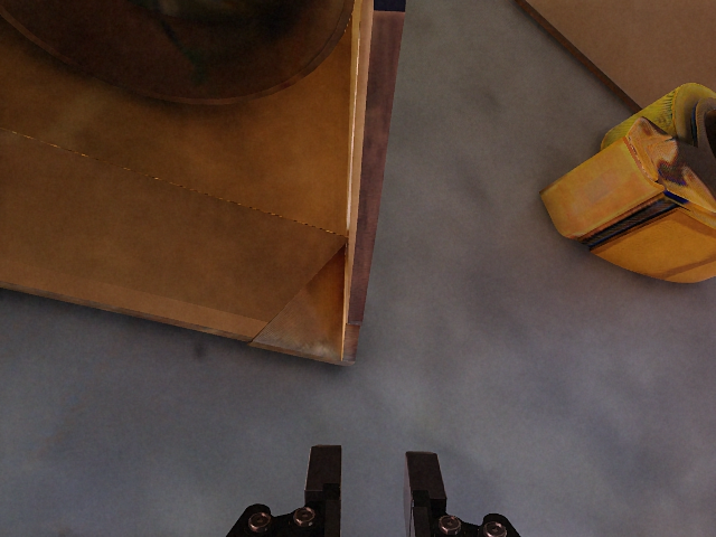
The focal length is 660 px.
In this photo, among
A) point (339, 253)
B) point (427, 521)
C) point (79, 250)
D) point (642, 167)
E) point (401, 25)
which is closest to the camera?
point (401, 25)

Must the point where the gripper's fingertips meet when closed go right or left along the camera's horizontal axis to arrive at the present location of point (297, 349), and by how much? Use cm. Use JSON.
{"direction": "left", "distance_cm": 2.6}

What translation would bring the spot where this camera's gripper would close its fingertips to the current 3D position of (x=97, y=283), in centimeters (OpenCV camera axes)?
(-8.8, -4.9, 3.3)

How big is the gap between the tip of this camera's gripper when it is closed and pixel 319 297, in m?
0.09

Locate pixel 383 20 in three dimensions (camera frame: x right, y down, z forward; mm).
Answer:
(4, -39, 105)

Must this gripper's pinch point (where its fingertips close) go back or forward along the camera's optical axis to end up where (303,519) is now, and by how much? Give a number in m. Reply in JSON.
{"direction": "back", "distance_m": 0.034}

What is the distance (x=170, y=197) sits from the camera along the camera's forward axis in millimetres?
239

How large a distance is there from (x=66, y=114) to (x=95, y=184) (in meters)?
0.03

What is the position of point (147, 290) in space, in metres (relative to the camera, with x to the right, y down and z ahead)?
(-0.070, 0.007, 0.222)

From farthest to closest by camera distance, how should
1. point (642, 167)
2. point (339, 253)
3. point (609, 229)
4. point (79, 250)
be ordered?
point (609, 229)
point (642, 167)
point (339, 253)
point (79, 250)

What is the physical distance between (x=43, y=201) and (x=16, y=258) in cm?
2.2

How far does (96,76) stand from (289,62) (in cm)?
6.9

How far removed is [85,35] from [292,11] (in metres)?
0.07

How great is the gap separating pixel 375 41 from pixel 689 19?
603mm

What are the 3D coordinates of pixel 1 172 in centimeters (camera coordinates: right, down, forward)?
(-11.2, -3.0, 20.9)

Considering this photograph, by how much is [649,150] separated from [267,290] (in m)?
0.21

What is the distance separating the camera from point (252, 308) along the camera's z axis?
0.789 ft

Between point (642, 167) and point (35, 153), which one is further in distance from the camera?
point (642, 167)

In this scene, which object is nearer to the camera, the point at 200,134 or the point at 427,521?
the point at 427,521

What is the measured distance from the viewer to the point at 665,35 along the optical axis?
0.55 metres

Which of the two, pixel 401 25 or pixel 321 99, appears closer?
pixel 401 25

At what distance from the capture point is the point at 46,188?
0.706 feet

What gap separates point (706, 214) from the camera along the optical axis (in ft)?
1.16

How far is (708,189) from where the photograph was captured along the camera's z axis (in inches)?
14.16

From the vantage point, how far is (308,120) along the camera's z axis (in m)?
0.29

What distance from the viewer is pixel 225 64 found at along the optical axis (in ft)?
0.83

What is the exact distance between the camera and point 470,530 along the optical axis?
152mm
